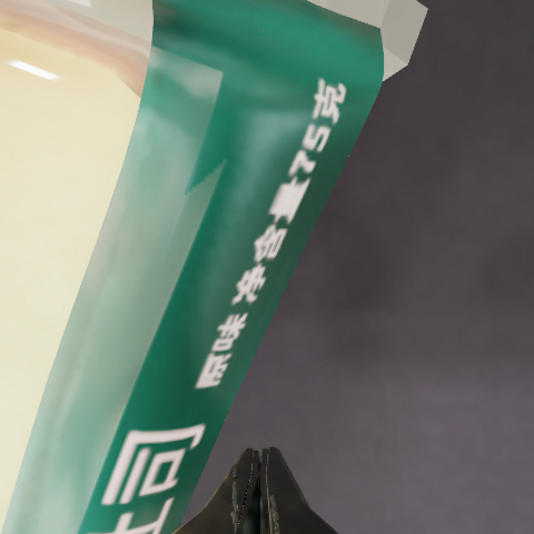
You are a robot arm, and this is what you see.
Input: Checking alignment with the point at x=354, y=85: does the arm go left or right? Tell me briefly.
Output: The point at x=354, y=85? right.
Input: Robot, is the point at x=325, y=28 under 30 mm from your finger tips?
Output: No
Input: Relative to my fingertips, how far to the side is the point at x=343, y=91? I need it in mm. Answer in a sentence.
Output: That's 12 mm to the right.
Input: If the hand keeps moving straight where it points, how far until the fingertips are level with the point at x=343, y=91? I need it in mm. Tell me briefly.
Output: Approx. 10 mm.
